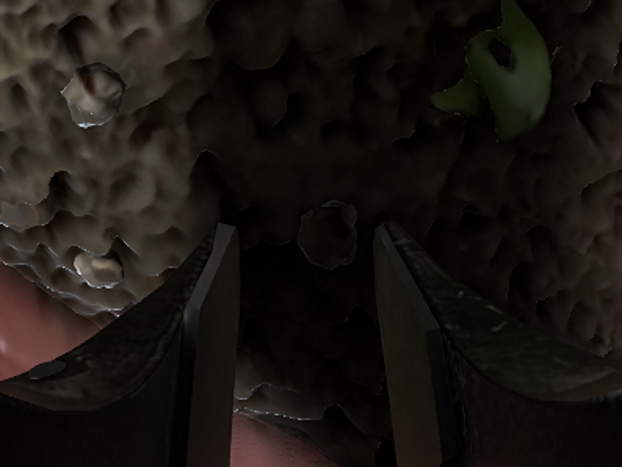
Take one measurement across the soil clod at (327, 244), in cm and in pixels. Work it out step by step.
Physical size ≈ 1.6 cm
Edge pixels: (327, 202), (327, 269)
Size in pixels = 269 - 202 = 67 px
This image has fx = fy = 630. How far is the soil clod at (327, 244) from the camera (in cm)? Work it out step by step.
Depth = focal length × physical size / size in pixels = 630 × 1.6 / 67 = 15.0 cm
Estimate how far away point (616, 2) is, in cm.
13.4
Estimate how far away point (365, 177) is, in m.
0.149
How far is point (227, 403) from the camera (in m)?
0.121
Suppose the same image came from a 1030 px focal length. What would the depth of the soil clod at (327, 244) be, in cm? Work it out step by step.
Depth = focal length × physical size / size in pixels = 1030 × 1.6 / 67 = 24.6 cm
